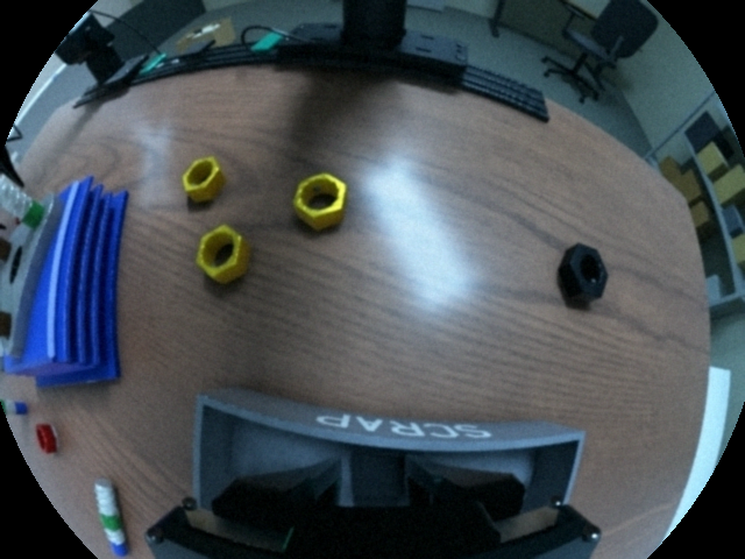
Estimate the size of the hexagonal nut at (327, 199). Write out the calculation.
Physical size ≈ 3.2 cm
Endpoints: (295, 210), (346, 193)
Size in the image = √((346 - 295)² + (210 - 193)²) = 54 px
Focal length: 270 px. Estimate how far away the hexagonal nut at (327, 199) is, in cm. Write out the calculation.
Distance = focal length × physical size / size in the image = 270 × 3.2 / 54 = 16.0 cm
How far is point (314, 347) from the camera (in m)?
0.14
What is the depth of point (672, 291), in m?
0.16
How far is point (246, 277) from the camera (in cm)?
15.4
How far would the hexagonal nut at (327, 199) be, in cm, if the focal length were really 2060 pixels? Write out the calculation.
Distance = focal length × physical size / size in the image = 2060 × 3.2 / 54 = 122.1 cm
